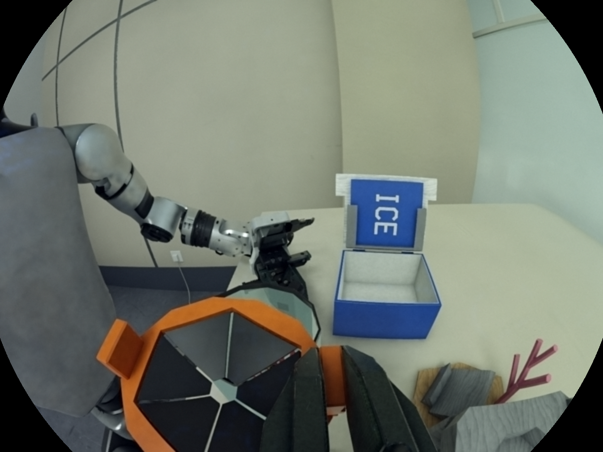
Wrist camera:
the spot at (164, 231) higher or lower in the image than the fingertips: higher
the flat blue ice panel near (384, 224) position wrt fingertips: right 11 cm / up 1 cm / forward 24 cm
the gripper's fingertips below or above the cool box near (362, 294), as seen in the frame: below
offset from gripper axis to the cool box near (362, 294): right 9 cm / down 10 cm
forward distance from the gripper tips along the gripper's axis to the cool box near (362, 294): 24 cm
